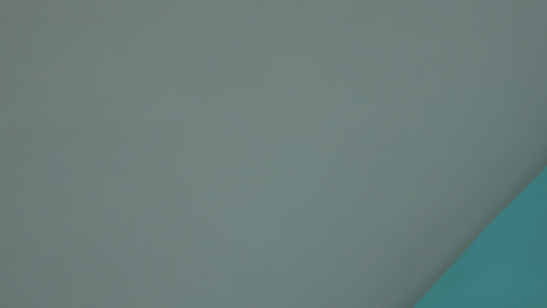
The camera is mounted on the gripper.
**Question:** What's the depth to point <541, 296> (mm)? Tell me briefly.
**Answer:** Looking through the camera, point <541, 296> is about 525 mm away.

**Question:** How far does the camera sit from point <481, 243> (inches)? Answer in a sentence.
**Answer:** In this image, the depth of point <481, 243> is roughly 24.6 in.

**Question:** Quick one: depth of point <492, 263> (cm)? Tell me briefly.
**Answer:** The camera sees point <492, 263> at a depth of 58.6 cm.

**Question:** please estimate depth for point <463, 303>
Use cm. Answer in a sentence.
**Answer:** The estimated depth of point <463, 303> from the camera is 57.2 cm.

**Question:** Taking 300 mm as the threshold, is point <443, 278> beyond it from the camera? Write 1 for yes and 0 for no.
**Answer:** 1

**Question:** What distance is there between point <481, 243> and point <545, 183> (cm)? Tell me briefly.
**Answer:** Point <481, 243> and point <545, 183> sit about 6.5 cm from each other.

